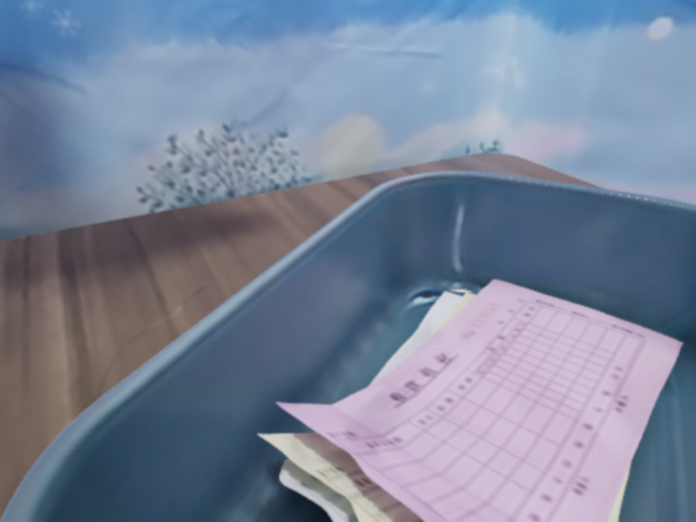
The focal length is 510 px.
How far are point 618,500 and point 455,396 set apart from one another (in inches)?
2.37

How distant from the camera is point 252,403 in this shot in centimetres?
16.1

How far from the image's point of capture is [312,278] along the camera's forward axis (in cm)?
18.5

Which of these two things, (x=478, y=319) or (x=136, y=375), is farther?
(x=478, y=319)

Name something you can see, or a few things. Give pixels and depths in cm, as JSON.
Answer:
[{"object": "purple paper receipt", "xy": [481, 407], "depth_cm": 18.7}]

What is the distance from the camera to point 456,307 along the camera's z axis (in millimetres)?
251

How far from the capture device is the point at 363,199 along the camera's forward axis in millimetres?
222

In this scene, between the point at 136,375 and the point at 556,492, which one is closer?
the point at 136,375

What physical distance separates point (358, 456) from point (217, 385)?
45 mm

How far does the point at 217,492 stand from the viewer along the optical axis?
0.494 feet

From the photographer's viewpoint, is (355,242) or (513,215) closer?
(355,242)

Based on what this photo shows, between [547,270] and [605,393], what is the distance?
0.074 m

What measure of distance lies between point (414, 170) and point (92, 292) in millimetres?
283

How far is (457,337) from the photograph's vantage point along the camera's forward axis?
0.743 ft

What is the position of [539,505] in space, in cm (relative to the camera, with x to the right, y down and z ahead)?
(5.5, 7.0, 14.5)

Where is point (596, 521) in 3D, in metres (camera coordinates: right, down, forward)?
(0.069, 0.073, 0.143)

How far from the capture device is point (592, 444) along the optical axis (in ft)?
0.564

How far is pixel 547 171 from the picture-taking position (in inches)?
17.67
